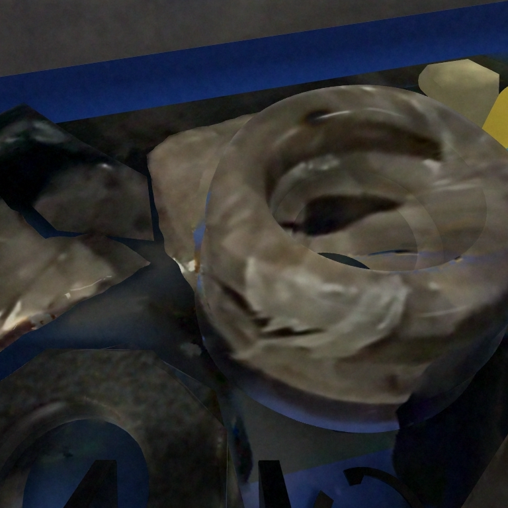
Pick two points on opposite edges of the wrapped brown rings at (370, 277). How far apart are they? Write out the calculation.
Actual size ≈ 14.6 cm
Endpoints: (310, 90), (418, 423)
Apparent size = √((418 - 310)² + (423 - 90)²) = 350 px
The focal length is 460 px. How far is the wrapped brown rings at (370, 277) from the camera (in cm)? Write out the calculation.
Distance from the camera = focal length × actual size / apparent size = 460 × 14.6 / 350 = 19.2 cm
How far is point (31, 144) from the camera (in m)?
0.30
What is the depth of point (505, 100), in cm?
19.4
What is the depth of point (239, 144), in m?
0.19
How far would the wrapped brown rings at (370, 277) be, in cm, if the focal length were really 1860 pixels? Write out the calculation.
Distance from the camera = focal length × actual size / apparent size = 1860 × 14.6 / 350 = 77.6 cm
